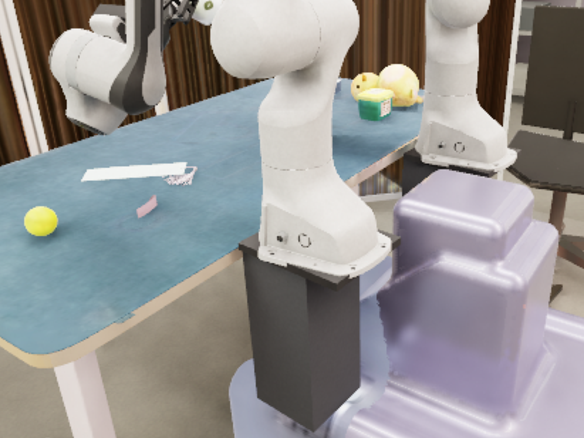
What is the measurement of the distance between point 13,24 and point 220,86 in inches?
31.62

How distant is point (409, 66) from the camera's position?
7.808 feet

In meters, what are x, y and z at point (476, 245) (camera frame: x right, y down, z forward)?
(0.307, 0.044, 0.950)

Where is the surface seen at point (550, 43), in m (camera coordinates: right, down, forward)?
(0.942, -0.640, 2.041)

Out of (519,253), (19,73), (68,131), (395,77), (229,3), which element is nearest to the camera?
(229,3)

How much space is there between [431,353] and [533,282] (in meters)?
0.24

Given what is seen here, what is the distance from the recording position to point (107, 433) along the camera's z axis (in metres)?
1.27

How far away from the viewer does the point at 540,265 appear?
98.2 cm

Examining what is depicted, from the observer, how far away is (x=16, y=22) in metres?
1.74

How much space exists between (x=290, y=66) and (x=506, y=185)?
1.649ft

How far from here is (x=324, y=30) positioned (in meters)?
0.80

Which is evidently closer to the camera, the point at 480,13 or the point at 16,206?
the point at 480,13

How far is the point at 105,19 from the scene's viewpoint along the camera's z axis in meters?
0.98

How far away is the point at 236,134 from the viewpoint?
1.49 meters

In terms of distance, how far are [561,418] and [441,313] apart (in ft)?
1.00

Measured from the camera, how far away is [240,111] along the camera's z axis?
5.481 feet

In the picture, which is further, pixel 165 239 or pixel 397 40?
pixel 397 40
